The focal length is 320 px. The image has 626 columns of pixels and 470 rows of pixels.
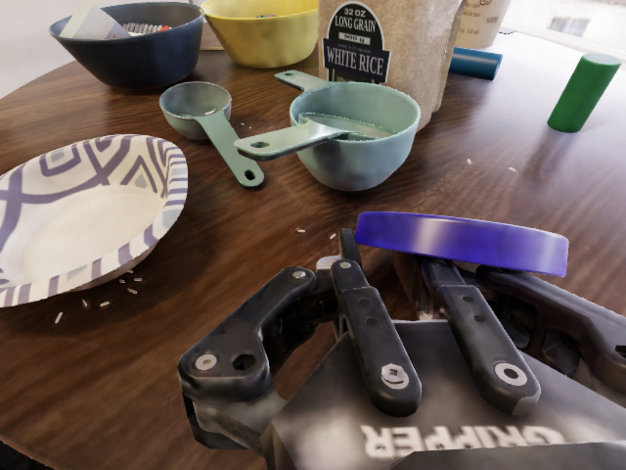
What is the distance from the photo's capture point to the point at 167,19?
17.90 inches

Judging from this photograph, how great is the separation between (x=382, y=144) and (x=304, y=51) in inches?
12.11

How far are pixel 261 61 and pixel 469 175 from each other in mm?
311

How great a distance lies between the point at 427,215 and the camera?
12.3cm

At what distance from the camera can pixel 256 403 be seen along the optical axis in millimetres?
83

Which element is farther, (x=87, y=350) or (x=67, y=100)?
(x=67, y=100)

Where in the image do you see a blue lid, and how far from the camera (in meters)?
[500,254], 0.114 meters

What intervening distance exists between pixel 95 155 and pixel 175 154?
0.07m

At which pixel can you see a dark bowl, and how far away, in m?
[185,33], 0.367 m

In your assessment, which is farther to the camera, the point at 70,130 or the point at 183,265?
the point at 70,130

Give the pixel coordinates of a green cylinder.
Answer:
(586,73)

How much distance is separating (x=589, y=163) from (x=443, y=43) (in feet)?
0.52

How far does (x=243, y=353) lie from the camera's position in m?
0.09

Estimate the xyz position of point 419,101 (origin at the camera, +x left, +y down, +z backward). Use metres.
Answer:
(-0.090, -0.114, -0.275)

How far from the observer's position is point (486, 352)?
0.08m

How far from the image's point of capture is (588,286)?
0.19m

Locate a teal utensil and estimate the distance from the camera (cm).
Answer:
(181,103), 32.1 cm

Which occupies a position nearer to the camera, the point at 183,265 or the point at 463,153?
the point at 183,265

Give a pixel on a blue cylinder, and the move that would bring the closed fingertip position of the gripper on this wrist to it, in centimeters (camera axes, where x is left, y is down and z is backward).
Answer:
(489, 66), offset (-17.2, -20.0, -20.1)

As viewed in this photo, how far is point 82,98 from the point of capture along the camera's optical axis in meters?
0.39

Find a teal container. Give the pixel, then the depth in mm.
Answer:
[393, 110], 256 mm

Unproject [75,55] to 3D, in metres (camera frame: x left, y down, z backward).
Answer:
(0.263, -0.199, -0.358)

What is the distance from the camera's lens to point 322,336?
0.17 m
